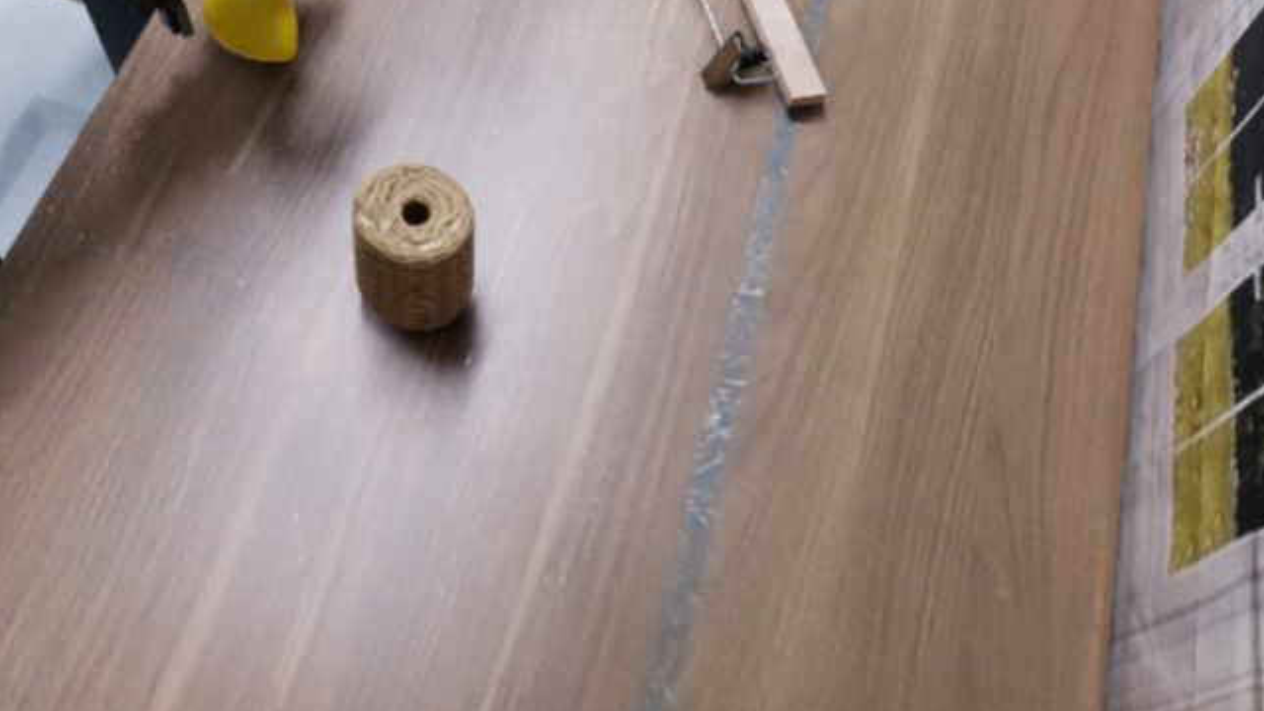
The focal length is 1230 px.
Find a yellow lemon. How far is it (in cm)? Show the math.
Location: (239, 0)
Edges: (201, 12), (293, 12)
Size in pixels = 293 − 201 = 92 px
Physical size ≈ 6.4 cm
Distance from the camera = focal length × physical size / size in pixels = 1230 × 6.4 / 92 = 85.6 cm
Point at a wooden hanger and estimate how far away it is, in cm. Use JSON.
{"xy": [777, 42], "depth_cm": 90.2}
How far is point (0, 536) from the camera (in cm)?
71.6
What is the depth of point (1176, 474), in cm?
72.0
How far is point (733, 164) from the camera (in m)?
0.87
